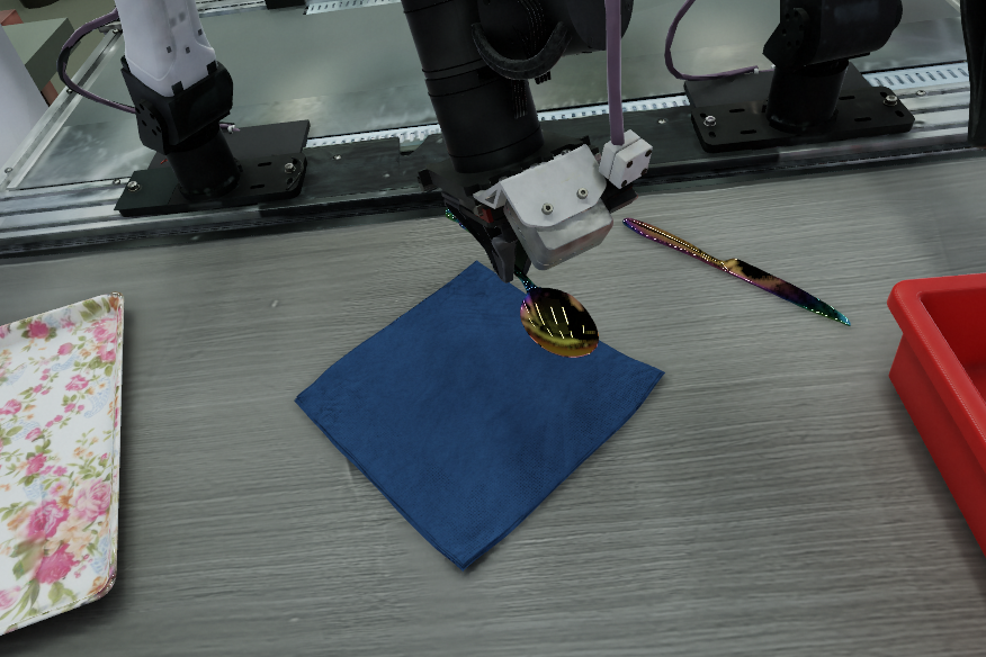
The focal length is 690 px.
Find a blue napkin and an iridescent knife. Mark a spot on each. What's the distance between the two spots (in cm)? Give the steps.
Blue napkin: at (409, 411), depth ~ 51.7 cm
Iridescent knife: at (778, 289), depth ~ 55.3 cm
Difference in the image plane ~ 30.6 cm
Depth difference = 55.3 - 51.7 = 3.6 cm
Total distance = sqrt(difference in the image plane**2 + depth difference**2) = sqrt(30.6**2 + 3.6**2) = 30.8 cm
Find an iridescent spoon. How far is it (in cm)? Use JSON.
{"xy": [550, 313], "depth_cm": 47.1}
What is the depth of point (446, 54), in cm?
36.9
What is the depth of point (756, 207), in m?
0.627
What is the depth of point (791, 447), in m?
0.460
